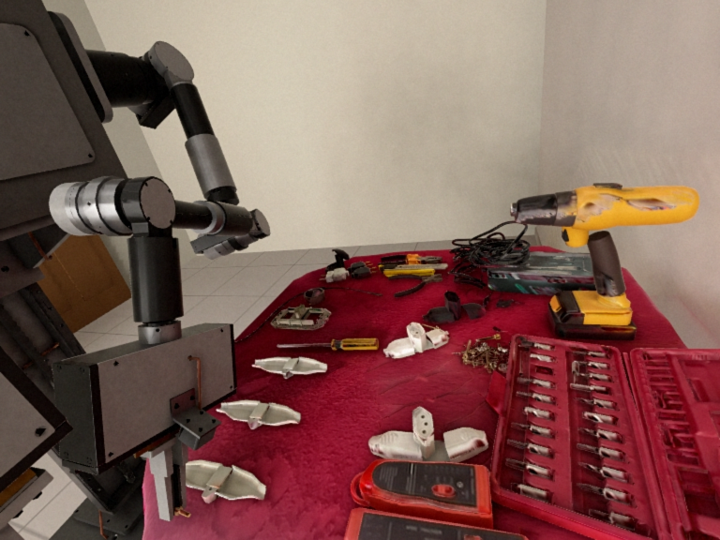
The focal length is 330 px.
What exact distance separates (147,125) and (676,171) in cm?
108.5

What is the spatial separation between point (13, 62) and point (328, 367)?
0.580 meters

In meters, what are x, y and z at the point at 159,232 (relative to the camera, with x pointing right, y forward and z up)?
(-0.194, 0.319, 0.037)

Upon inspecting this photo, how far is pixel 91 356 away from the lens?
0.268 metres

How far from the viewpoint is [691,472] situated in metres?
0.277

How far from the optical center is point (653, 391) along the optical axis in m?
0.348

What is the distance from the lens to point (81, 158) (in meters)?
0.489

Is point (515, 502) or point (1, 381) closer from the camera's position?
point (1, 381)

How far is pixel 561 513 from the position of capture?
269 millimetres

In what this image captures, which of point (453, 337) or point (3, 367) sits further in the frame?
point (453, 337)

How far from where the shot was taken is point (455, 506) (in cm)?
28.1

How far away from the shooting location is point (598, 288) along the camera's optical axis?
1.461ft

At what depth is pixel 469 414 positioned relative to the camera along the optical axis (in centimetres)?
38.7

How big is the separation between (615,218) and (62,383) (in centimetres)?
56.6

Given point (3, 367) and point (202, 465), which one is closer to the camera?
point (3, 367)

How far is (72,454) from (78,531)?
83.9cm

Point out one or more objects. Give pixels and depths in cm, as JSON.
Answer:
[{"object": "white socket housing", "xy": [416, 334], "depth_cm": 50.4}, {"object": "red bit case", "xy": [666, 402], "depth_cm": 33.4}, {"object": "yellow cordless drill", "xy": [646, 203], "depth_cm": 37.4}]

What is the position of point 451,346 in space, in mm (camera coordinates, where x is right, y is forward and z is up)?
(138, 497, -115)
